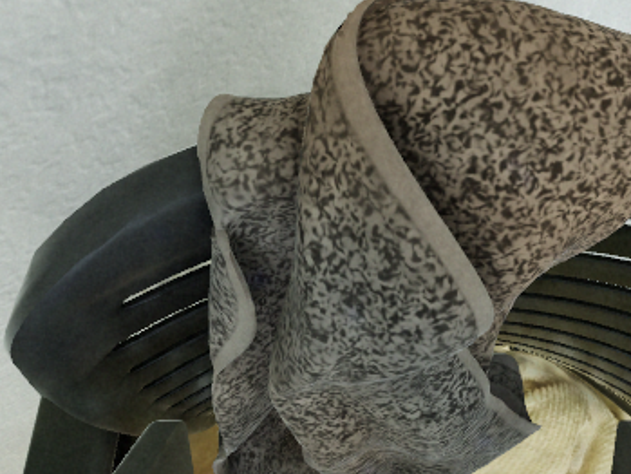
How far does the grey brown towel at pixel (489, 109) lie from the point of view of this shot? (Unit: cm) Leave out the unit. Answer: 14.2
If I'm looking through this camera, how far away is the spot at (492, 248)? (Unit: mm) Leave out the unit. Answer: 156
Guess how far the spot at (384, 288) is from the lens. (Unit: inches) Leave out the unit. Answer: 5.6
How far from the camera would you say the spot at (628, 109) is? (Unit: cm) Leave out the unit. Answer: 14.2
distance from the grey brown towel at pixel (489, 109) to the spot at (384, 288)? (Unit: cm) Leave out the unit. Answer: 6.4
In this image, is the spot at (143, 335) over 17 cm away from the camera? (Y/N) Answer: Y.
